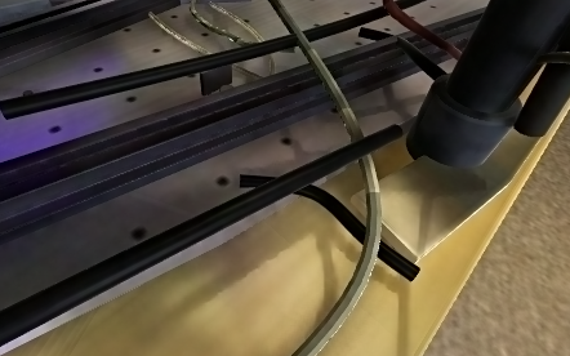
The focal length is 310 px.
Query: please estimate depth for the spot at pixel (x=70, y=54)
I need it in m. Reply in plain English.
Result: Its depth is about 0.190m.
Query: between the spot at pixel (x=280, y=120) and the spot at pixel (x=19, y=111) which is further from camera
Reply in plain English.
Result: The spot at pixel (x=280, y=120), I'd say.
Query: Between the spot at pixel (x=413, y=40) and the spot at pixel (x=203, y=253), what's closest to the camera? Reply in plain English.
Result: It's the spot at pixel (x=203, y=253).
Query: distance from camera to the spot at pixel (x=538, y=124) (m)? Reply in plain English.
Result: 0.133m from the camera.
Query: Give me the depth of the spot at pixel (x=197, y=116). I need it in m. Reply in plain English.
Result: Roughly 0.140m from the viewpoint.
